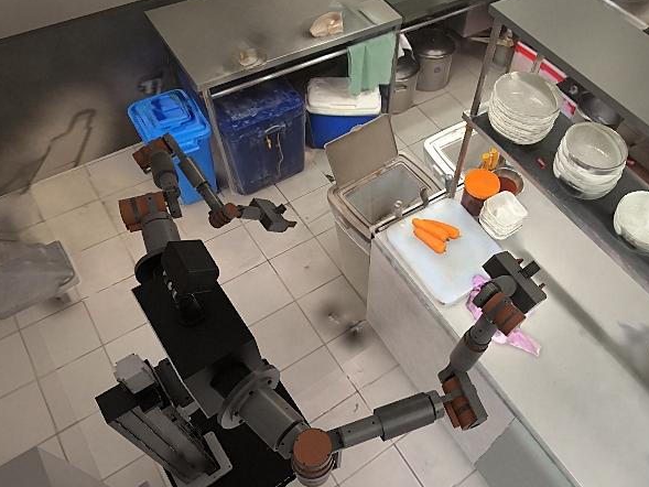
Question: camera to the white cutting board at (x=447, y=278) distance pls
(Unit: metres)
Answer: 1.93

Question: Looking at this photo, what's the depth of the small white bowl at (x=508, y=206)? (Unit: metres)
Answer: 2.02

Question: Hey, which is nearer the camera, pixel (x=471, y=224) or the large white bowl at (x=527, y=92)?
Answer: large white bowl at (x=527, y=92)

Question: Please tell me the depth of the wide white bowl at (x=644, y=225) as seen from the camera. (Unit: metres)
Answer: 1.44

